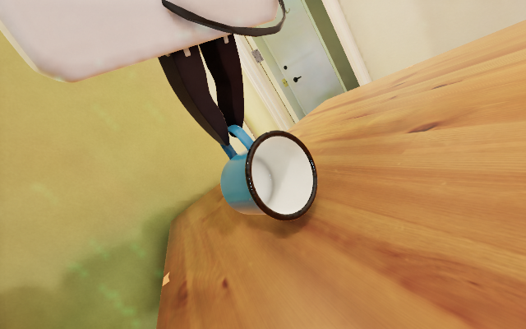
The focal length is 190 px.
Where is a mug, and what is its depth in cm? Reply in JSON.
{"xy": [288, 194], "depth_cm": 23.4}
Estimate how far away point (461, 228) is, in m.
0.12
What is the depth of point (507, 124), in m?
0.17
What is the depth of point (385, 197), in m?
0.18
